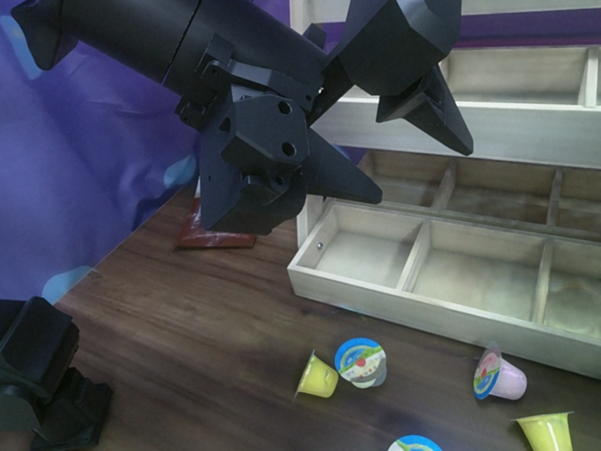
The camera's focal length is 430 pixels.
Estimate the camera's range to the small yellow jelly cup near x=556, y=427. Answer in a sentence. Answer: The small yellow jelly cup near x=556, y=427 appears at a camera distance of 13.3 in.
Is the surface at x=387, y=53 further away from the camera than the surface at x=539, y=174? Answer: no
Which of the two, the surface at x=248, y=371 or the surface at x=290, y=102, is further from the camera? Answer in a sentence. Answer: Checking the surface at x=248, y=371 against the surface at x=290, y=102, the farther from the camera turns out to be the surface at x=248, y=371.
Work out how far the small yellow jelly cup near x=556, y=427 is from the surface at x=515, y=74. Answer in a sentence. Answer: A straight line from the small yellow jelly cup near x=556, y=427 to the surface at x=515, y=74 would be 12.9 in long.
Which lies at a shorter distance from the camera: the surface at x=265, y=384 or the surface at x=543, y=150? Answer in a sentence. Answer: Of the surface at x=543, y=150 and the surface at x=265, y=384, the one nearer the lens is the surface at x=543, y=150.
